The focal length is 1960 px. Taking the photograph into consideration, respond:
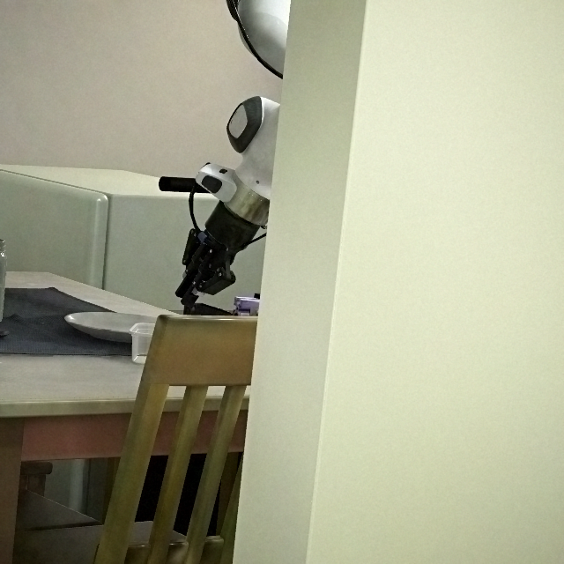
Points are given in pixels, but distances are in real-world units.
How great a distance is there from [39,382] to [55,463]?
224.1cm

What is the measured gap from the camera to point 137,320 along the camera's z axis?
3.33 metres

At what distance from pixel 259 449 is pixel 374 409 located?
0.403 feet

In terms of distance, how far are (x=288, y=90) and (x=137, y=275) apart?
317.9cm

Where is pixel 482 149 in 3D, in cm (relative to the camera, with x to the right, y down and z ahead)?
(18.3, -12.1, 179.2)

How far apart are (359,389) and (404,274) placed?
11.1 centimetres

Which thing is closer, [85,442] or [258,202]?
[85,442]

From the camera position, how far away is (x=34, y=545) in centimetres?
305.0

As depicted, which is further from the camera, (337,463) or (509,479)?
(509,479)

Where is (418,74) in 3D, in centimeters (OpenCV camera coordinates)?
(12.0, -18.4, 173.8)

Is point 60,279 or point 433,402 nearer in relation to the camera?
point 433,402

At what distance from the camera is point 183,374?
2.60 metres

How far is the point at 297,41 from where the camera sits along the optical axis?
1781 mm

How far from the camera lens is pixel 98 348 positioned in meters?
3.11

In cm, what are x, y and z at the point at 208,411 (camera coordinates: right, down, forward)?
(-10.5, 18.6, 281.2)

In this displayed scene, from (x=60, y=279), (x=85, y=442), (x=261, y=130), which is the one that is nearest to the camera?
(x=85, y=442)

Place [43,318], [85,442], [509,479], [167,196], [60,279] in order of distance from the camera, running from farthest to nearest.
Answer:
[167,196], [60,279], [43,318], [85,442], [509,479]

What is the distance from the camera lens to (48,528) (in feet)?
10.39

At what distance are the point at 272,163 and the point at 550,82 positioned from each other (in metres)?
1.16

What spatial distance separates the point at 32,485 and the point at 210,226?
85.1 centimetres

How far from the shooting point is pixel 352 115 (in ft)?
5.61

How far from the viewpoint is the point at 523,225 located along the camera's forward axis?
1834mm

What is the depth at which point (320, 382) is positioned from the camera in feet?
5.72
